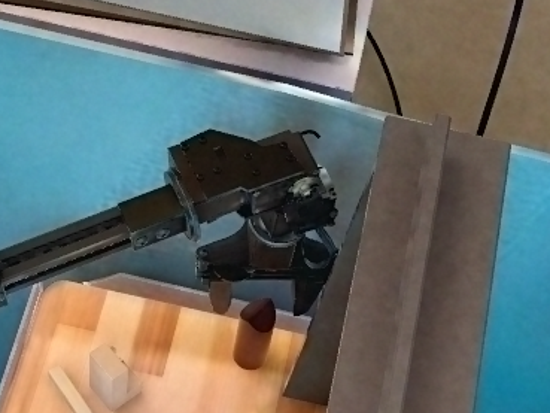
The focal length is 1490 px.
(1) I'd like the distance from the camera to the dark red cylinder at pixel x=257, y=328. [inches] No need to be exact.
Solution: 43 in.
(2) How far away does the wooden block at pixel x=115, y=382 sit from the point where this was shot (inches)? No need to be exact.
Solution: 43 in.
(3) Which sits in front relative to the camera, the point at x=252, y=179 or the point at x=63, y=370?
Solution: The point at x=252, y=179.
